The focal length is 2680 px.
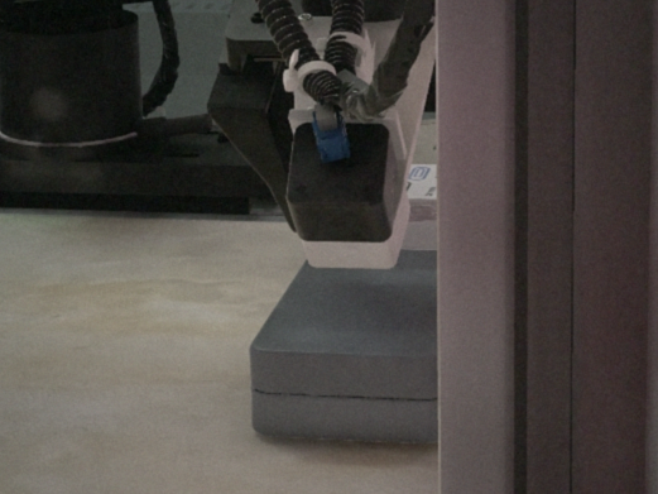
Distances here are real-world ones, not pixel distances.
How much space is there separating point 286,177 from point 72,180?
0.763 feet

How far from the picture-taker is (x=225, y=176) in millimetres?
1174

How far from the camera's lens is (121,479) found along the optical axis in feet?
2.881

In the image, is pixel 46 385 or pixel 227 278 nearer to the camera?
pixel 46 385

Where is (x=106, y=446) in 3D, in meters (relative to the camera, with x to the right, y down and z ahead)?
(-0.075, 0.068, 0.908)

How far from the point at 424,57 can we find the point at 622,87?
0.551 metres

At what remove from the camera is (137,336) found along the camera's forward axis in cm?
101.8

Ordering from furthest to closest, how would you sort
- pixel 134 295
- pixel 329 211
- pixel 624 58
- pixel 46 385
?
pixel 134 295 → pixel 46 385 → pixel 329 211 → pixel 624 58

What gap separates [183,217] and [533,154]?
80.6 centimetres

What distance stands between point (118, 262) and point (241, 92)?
178 millimetres

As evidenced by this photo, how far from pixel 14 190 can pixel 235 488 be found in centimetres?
35.8

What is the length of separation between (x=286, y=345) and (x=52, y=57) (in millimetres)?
314

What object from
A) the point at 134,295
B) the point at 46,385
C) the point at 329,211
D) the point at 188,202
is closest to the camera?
the point at 329,211

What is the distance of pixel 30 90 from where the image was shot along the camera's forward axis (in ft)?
3.883

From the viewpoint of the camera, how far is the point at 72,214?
1184 millimetres

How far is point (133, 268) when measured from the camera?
1101 millimetres

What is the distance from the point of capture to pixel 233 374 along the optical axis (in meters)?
0.975

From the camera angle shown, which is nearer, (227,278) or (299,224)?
(299,224)

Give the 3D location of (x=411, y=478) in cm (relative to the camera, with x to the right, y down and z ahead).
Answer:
(2.7, 7.5, 87.4)

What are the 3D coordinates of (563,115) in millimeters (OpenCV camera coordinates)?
(33, -18, 371)

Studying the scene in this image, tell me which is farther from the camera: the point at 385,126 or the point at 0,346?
the point at 0,346

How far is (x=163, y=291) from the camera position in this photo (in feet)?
3.515

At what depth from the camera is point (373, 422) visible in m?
0.900
